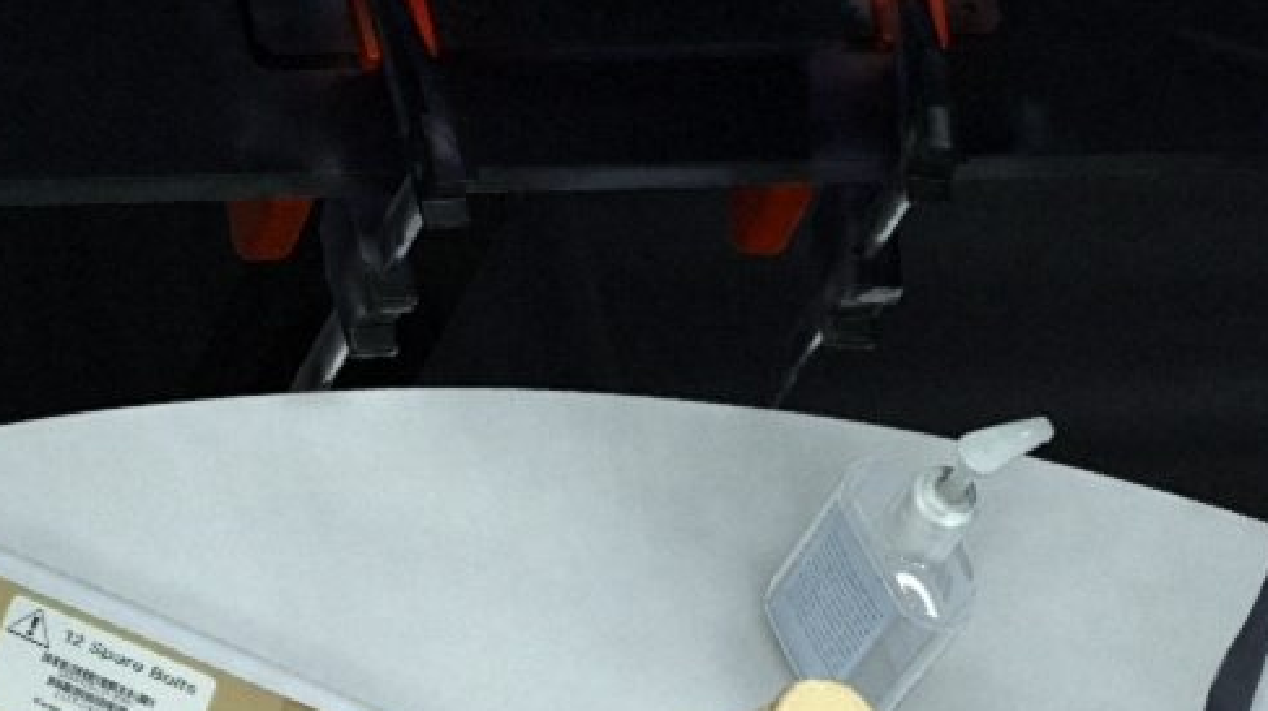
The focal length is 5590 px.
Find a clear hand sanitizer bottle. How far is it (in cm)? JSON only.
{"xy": [876, 529], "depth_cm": 213.3}
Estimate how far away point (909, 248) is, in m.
3.236
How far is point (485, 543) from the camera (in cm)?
219.5
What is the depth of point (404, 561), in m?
2.180
